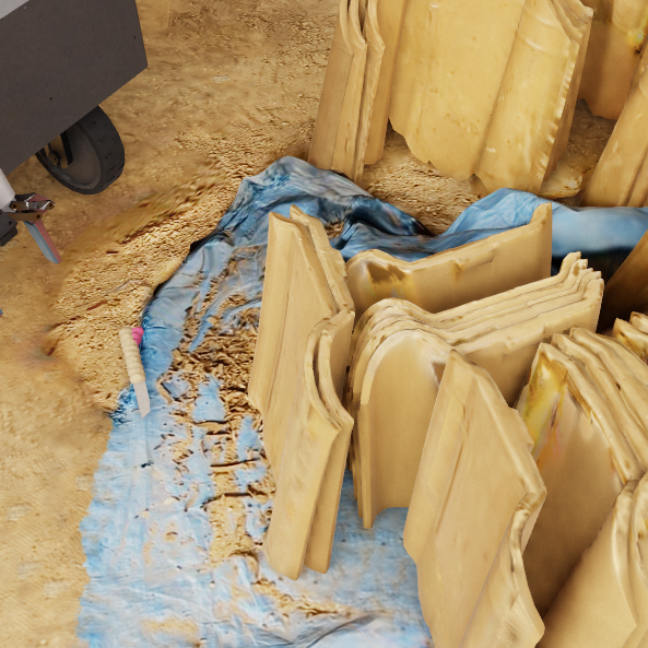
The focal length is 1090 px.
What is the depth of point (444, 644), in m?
1.057
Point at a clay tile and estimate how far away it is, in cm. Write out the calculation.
Position in the image: (305, 290)
Edge pixels: (289, 218), (299, 575)
Size in pixels = sqrt((299 - 289)^2 + (575 - 218)^2) = 357 px
Real size: about 37.3 cm
Depth = focal length * real size / size in pixels = 1090 * 37.3 / 357 = 113.9 cm
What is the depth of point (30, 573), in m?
1.194
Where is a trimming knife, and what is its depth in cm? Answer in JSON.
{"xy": [126, 333], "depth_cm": 143.2}
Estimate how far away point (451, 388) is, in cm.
95.1
